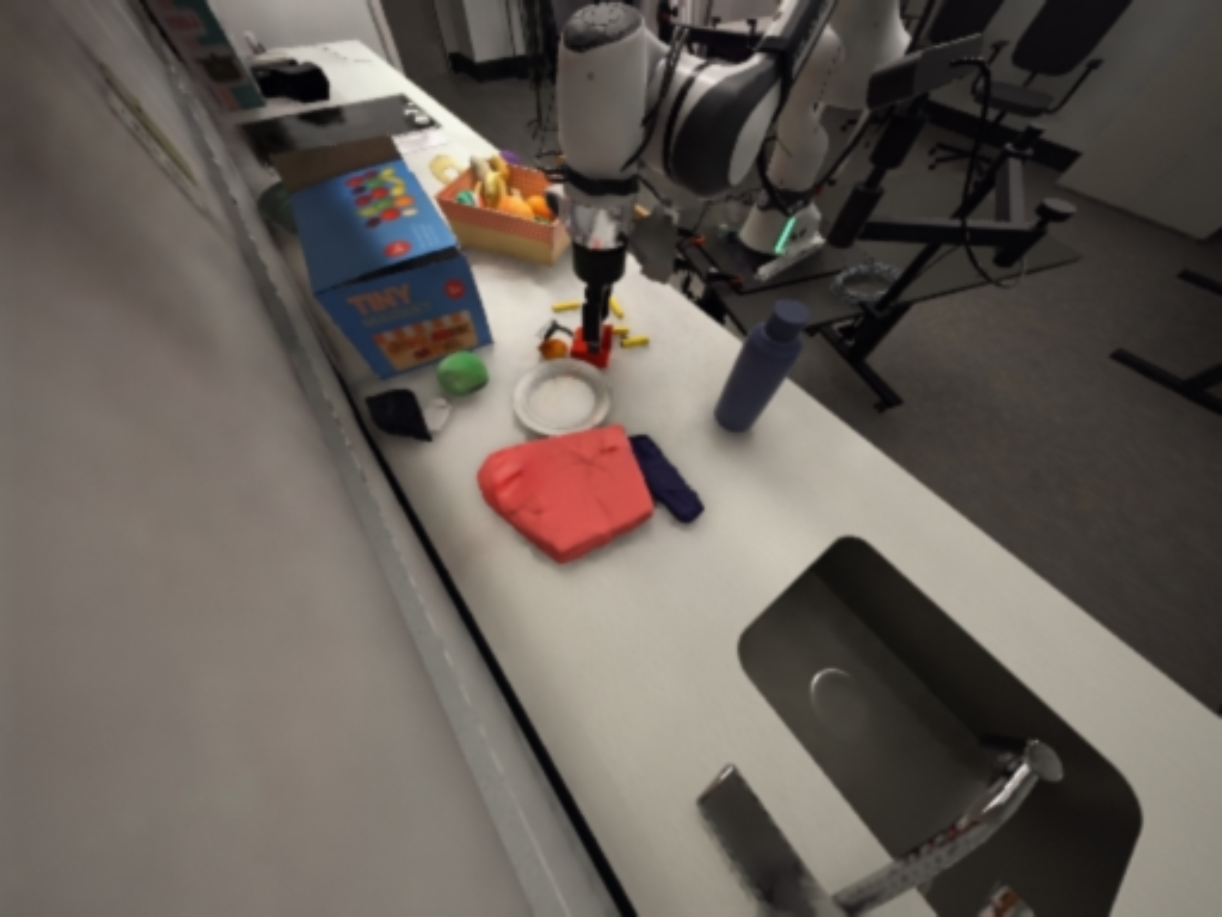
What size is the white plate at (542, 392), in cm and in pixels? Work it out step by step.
Physical span: about 15.9 cm
Edges: (513, 405), (610, 386)
Span in pixels = sqrt((610 - 513)^2 + (405 - 386)^2) = 99 px
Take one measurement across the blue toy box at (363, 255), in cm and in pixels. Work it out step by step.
Physical span: about 19.3 cm
Edges: (308, 274), (448, 227)
Span in pixels = sqrt((448 - 308)^2 + (274 - 227)^2) = 148 px
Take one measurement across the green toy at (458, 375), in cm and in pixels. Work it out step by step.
Physical span: about 7.4 cm
Edges: (441, 384), (484, 363)
Span in pixels = sqrt((484 - 441)^2 + (384 - 363)^2) = 48 px
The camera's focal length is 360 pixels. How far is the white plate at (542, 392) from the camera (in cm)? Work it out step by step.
Depth = focal length * physical span / span in pixels = 360 * 15.9 / 99 = 57.8 cm
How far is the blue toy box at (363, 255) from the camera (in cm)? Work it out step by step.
Depth = focal length * physical span / span in pixels = 360 * 19.3 / 148 = 46.9 cm
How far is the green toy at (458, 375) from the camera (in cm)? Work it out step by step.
Depth = focal length * physical span / span in pixels = 360 * 7.4 / 48 = 55.5 cm
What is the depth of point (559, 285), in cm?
73.3
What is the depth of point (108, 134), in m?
0.355
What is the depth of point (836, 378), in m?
1.817
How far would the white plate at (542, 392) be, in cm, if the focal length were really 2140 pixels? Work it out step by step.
Depth = focal length * physical span / span in pixels = 2140 * 15.9 / 99 = 343.7 cm
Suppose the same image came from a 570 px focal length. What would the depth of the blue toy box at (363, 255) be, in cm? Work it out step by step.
Depth = focal length * physical span / span in pixels = 570 * 19.3 / 148 = 74.3 cm
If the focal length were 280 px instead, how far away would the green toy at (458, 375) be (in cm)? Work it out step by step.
Depth = focal length * physical span / span in pixels = 280 * 7.4 / 48 = 43.2 cm
